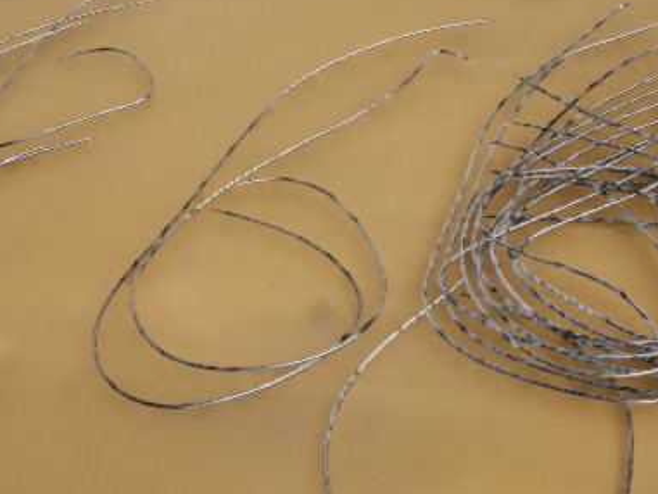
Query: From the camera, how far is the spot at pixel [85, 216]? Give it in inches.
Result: 8.1 in or so.
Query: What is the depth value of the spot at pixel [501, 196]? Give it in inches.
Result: That's 7.3 in.
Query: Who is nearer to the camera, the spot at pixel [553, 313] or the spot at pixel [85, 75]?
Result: The spot at pixel [553, 313].
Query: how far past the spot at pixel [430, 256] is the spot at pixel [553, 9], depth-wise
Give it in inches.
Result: by 2.1 in
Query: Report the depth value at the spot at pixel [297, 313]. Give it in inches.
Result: The depth is 6.8 in.
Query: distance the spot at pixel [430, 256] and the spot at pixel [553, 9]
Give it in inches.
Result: Roughly 3.3 in in a straight line.
